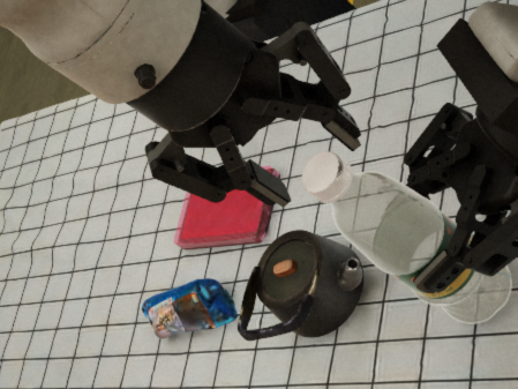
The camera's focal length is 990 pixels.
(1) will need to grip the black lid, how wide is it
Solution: 60 mm.
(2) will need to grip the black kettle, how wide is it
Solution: 101 mm.
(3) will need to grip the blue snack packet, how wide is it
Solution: 49 mm.
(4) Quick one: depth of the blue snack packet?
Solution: 1020 mm.
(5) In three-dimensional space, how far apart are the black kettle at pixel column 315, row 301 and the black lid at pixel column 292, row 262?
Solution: 42 mm.
